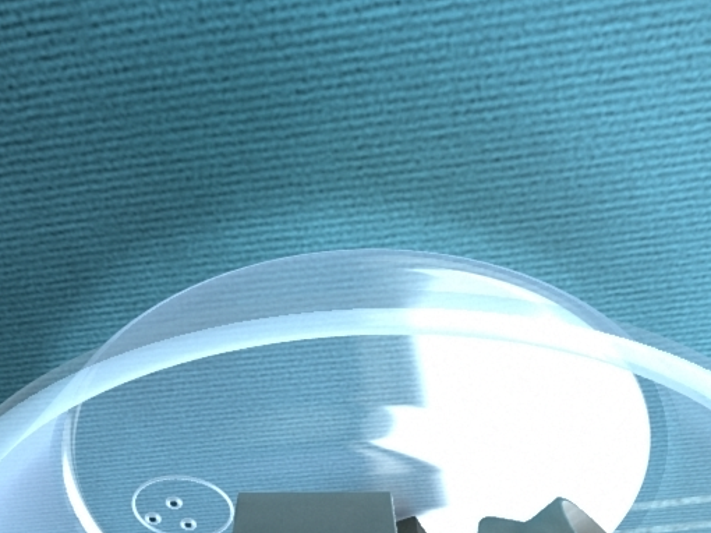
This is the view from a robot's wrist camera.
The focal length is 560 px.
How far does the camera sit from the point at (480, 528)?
173 mm
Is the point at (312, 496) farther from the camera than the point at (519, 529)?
No
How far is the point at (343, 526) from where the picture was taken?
96 mm
